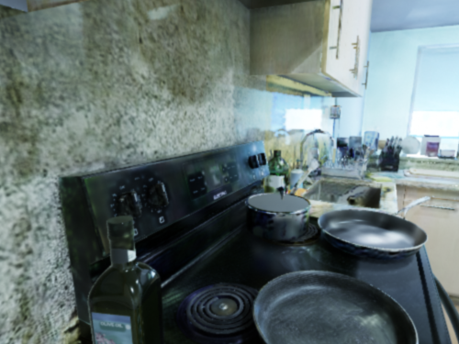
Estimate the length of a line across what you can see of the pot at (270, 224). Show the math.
True size ≈ 19.9 cm
Edge pixels: (246, 219), (308, 224)
Size in the image = sqrt((308 - 246)^2 + (224 - 219)^2) = 62 px
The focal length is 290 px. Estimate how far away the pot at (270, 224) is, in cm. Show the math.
Depth = focal length * true size / size in the image = 290 * 19.9 / 62 = 93.1 cm
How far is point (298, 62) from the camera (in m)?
1.047
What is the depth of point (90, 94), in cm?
54.6
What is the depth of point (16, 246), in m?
0.461
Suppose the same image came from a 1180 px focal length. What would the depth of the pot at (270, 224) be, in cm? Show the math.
Depth = focal length * true size / size in the image = 1180 * 19.9 / 62 = 378.7 cm
